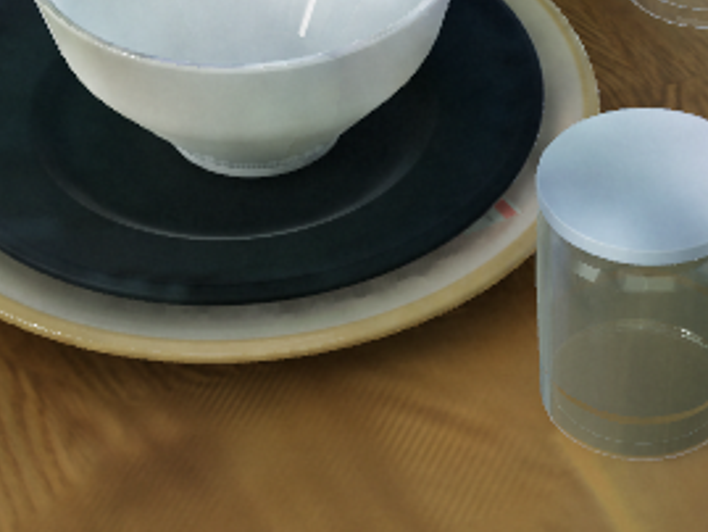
depth reading for the short clear container at pixel column 601, row 377 = 97 cm.
point column 261, row 254 depth estimate = 104 cm.
point column 138, row 430 depth (from camera) = 101 cm.
point column 461, row 53 distance to camera = 112 cm.
